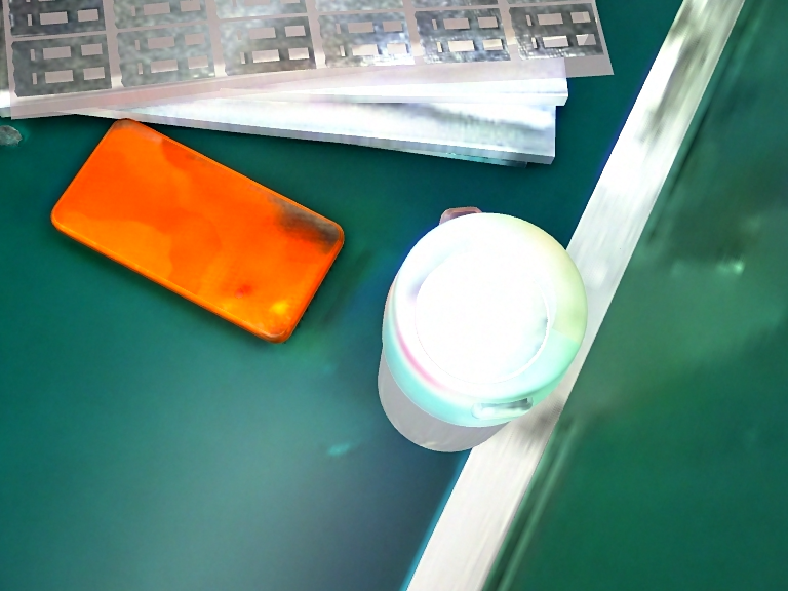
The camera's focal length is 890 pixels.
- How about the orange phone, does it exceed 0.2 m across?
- no
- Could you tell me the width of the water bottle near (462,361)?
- 0.083 m
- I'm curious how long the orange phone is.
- 0.170 m
